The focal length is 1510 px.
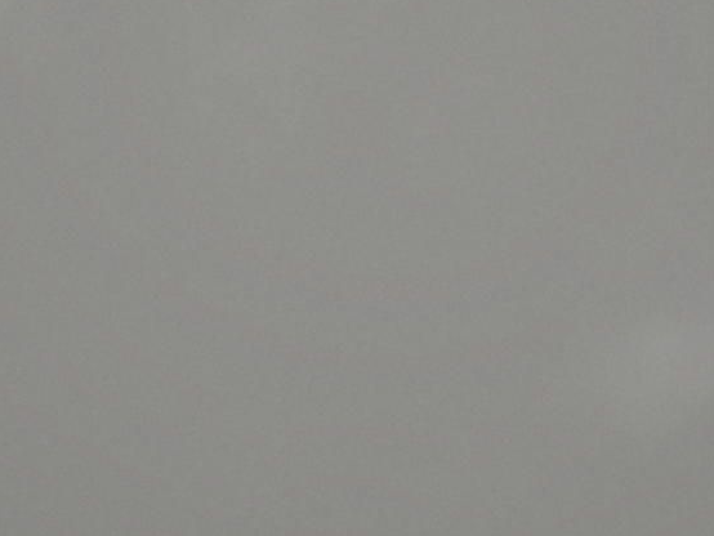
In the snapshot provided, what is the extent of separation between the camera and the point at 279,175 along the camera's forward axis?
51.9 cm

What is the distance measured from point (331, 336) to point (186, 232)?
0.212 feet

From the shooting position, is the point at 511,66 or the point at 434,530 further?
the point at 434,530

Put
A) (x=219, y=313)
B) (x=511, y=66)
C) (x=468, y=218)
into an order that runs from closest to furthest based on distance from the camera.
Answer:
(x=511, y=66), (x=468, y=218), (x=219, y=313)

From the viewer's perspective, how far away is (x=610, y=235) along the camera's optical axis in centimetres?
47.2

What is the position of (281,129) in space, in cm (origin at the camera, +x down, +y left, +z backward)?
(-4.6, 2.5, -50.9)

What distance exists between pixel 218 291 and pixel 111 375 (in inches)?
2.95

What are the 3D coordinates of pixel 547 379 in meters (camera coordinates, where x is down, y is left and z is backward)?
(0.038, -0.065, -0.512)

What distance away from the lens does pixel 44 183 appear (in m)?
0.570

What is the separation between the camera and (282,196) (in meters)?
0.523

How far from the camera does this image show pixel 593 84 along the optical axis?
44.9cm

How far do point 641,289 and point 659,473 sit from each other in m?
0.073

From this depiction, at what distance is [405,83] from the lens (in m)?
0.478

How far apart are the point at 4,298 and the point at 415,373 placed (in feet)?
0.585

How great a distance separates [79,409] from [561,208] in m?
0.245

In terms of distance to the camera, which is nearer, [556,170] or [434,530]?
[556,170]

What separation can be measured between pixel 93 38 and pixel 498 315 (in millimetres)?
167

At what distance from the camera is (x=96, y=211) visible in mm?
565

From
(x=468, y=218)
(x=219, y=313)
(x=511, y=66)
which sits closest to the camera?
(x=511, y=66)

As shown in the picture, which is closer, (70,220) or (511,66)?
(511,66)

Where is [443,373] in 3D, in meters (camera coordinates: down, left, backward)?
(0.037, -0.031, -0.531)

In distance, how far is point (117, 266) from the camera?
575mm

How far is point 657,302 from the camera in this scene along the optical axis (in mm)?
477
